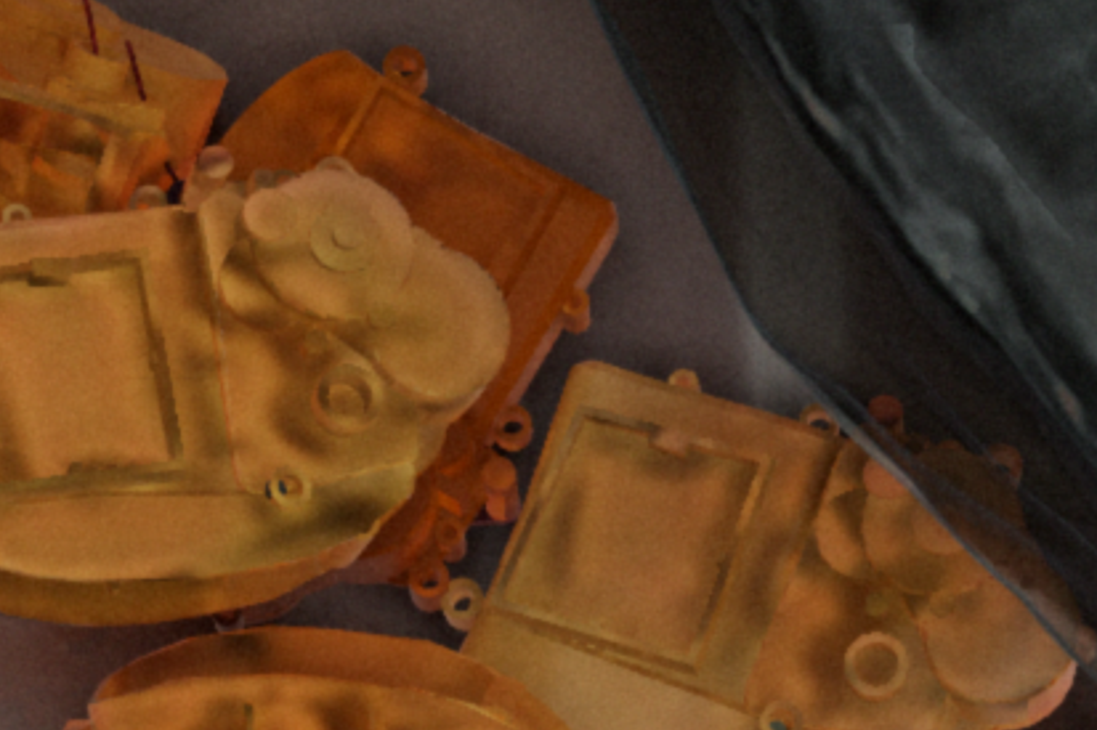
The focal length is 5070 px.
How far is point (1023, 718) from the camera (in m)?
0.89
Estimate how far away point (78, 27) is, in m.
0.93
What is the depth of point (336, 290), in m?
0.87
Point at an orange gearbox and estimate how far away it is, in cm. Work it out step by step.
Position in the image: (94, 412)
Edge pixels: (201, 154), (201, 615)
Span in pixels = 615 - 154 = 461 px
Real span ~ 8.0 cm
Distance = focal length * real span / span in pixels = 5070 * 8.0 / 461 = 88.0 cm
